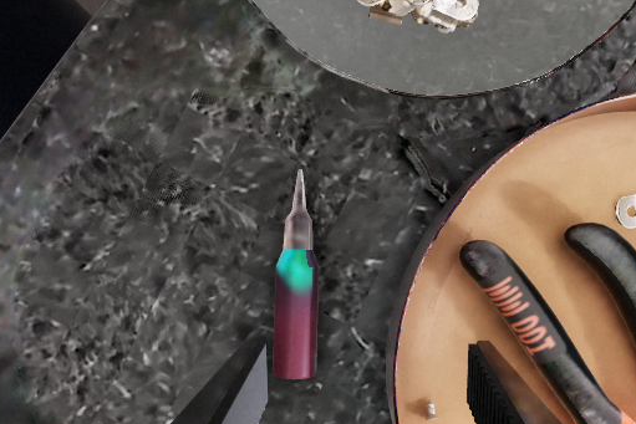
claw tip to pixel (174,259) distance:
9.8 centimetres.
camera-to-pixel (594,220) distance:
22.7 centimetres.
fingertips to pixel (162,249):
10.4 centimetres.
pixel (594,220) L-R distance from jaws:
Right 9.8 centimetres.
